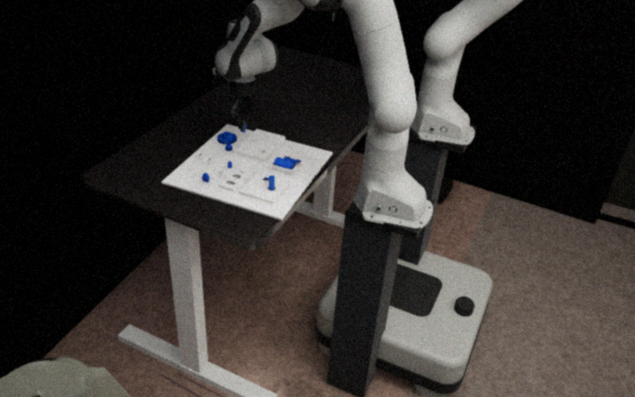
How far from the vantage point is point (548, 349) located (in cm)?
231.9

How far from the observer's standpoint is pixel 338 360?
2033mm

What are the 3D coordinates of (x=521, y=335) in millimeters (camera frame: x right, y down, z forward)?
(804, 541, 2366)

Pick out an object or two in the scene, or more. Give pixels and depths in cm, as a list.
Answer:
- white task board (259, 161): 184.4 cm

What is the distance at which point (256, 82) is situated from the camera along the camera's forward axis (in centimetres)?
230.2

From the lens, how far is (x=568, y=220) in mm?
2996

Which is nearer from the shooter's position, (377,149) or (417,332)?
(377,149)

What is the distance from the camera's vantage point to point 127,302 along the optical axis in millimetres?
2385

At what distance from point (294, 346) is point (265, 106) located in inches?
35.41

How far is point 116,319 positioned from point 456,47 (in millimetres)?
1592

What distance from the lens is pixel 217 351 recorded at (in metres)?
2.22

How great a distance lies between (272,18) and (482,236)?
1.75 m

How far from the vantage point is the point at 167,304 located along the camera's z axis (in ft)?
7.84

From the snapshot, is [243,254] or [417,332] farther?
[243,254]

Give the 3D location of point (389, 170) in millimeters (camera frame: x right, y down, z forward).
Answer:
(189, -73, 1569)

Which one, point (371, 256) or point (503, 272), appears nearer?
point (371, 256)

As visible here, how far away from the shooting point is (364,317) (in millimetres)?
1867

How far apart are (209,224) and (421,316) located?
0.90 m
